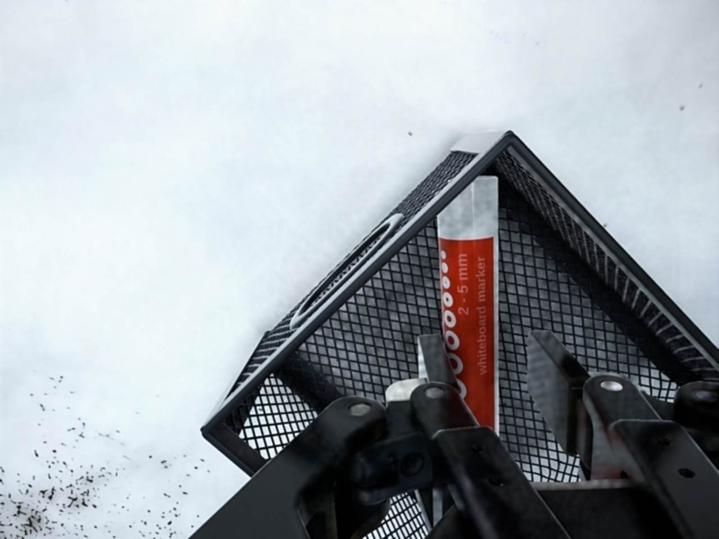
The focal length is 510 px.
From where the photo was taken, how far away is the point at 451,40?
0.15m

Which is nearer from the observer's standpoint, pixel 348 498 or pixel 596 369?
pixel 348 498

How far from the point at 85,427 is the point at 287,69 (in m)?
0.15

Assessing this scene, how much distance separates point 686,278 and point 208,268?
6.42 inches

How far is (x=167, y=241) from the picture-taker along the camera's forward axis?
6.82 inches

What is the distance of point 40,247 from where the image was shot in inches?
6.89

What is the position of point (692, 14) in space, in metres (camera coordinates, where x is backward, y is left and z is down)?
(-0.151, -0.099, -0.076)

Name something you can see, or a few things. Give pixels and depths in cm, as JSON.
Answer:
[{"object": "black mesh box", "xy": [675, 348], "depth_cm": 15.8}]

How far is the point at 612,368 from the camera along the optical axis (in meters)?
0.18

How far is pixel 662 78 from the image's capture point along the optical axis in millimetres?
156

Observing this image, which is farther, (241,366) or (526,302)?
(526,302)

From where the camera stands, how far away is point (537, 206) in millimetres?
150

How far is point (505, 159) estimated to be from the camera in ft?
0.42

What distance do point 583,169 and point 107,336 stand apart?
0.569 ft

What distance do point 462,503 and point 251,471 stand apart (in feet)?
0.19

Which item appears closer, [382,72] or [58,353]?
[382,72]

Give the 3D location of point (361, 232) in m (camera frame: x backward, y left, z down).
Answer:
(-0.171, -0.001, -0.013)

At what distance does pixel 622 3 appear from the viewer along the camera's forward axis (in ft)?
0.49
